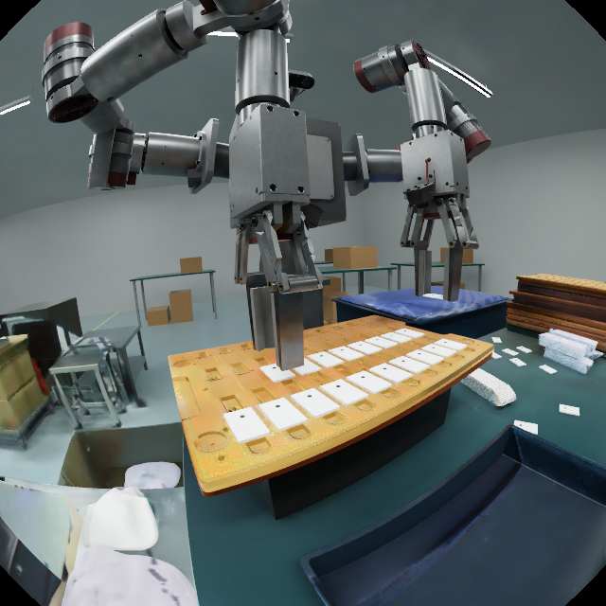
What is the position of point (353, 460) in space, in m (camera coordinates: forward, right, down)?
(0.211, 0.044, 0.137)

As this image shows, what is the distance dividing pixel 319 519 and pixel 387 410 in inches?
4.60

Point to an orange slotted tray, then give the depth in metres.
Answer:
(211, 446), 0.146 metres

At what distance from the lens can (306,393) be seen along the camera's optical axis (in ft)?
0.672

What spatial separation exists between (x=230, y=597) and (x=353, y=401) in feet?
0.574

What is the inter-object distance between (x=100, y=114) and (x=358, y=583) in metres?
0.641

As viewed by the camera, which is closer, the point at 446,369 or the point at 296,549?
the point at 296,549

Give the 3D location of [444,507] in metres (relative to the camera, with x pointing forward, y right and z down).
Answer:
(0.169, 0.122, 0.176)

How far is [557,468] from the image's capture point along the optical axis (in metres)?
0.148

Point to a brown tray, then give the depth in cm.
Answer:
(535,308), 51.0 cm

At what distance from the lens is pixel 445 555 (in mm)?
122

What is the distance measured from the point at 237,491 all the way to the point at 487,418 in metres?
0.315

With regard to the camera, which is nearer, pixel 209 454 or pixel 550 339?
pixel 209 454

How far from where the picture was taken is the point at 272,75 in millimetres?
182

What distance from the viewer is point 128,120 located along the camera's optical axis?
417mm

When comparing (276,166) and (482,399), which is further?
(482,399)

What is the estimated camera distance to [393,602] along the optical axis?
0.094 meters

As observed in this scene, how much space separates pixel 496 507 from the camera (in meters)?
0.149

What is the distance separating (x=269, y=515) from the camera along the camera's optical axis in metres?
0.187
